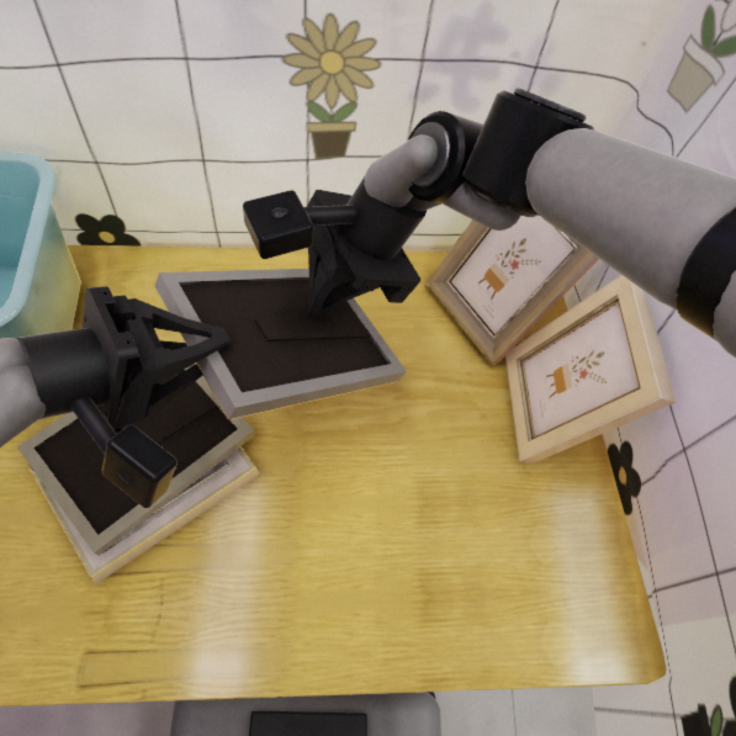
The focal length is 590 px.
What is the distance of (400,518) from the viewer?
64.7cm

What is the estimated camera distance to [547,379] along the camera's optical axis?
2.247ft

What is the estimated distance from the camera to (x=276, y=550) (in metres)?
0.617

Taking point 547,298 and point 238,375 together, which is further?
point 547,298

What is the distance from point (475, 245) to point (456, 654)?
461 mm

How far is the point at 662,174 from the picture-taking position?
0.279 metres

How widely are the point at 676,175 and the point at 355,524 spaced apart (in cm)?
47.0

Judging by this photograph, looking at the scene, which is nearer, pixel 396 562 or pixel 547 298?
pixel 396 562

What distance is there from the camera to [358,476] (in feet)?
2.179

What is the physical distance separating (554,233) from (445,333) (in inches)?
7.09

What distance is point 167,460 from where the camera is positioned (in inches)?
14.87

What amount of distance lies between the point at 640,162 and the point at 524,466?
1.496 feet

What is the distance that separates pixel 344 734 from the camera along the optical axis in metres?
0.993

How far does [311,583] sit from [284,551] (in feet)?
0.142

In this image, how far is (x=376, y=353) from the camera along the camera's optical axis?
0.575 meters

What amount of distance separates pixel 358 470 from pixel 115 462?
33.2 centimetres

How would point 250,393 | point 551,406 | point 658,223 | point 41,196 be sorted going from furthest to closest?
point 551,406
point 41,196
point 250,393
point 658,223

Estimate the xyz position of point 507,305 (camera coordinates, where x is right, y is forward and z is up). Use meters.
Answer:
(0.168, 0.723, 0.075)

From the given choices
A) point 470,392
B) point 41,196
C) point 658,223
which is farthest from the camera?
point 470,392

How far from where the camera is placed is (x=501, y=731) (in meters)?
1.208

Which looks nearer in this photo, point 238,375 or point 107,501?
point 238,375

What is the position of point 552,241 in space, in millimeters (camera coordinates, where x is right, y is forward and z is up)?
(205, 667, 140)

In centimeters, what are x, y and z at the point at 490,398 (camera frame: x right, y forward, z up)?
(14.9, 72.9, -3.8)
